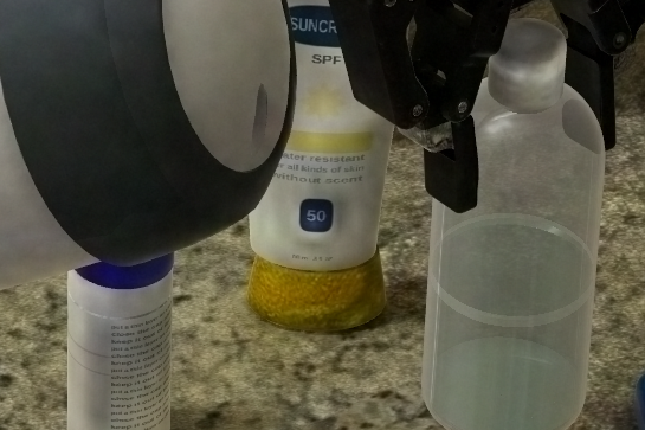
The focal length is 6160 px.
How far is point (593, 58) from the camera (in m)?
2.11
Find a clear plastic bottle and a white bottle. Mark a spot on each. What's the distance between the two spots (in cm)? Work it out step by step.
Clear plastic bottle: pixel (521, 374), depth ≈ 214.1 cm
White bottle: pixel (115, 340), depth ≈ 213.2 cm
Gap across the image ≈ 14.1 cm
Depth gap = 214.1 - 213.2 = 0.9 cm
Distance = √(gap across the image² + depth gap²) = √(14.1² + 0.9²) = 14.1 cm
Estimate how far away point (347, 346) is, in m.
2.23
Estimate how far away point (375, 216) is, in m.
2.22
